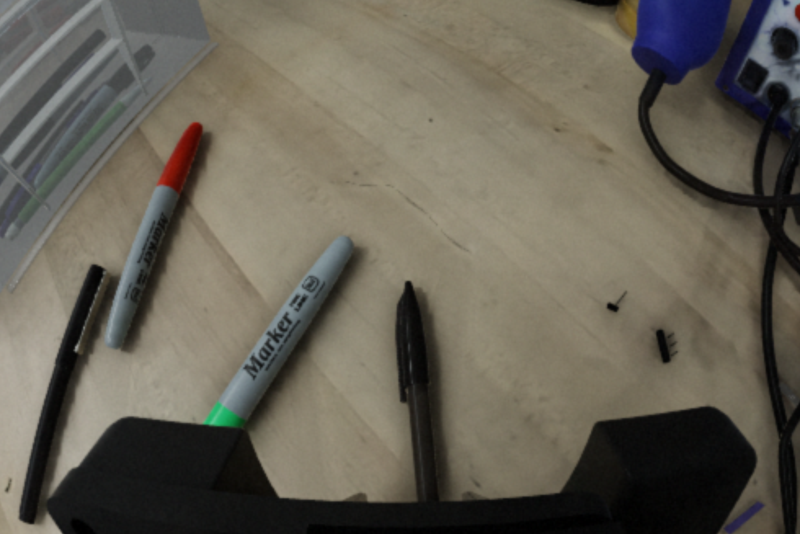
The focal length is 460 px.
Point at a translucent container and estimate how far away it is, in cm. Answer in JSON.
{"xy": [80, 61], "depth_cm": 21.1}
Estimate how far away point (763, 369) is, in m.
0.16
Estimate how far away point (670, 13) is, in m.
0.17
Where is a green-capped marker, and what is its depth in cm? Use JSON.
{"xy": [317, 280], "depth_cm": 18.8}
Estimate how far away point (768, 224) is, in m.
0.17
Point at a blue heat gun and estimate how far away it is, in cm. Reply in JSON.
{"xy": [694, 15], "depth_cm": 17.0}
